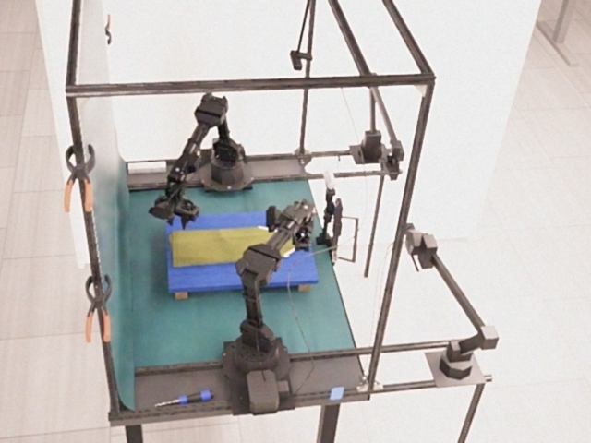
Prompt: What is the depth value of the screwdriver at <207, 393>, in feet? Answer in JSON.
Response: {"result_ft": 7.8}

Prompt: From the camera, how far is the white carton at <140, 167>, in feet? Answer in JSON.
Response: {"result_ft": 10.4}

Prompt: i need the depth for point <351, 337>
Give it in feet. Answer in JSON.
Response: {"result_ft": 8.5}

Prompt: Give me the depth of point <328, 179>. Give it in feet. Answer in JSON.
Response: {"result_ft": 8.9}

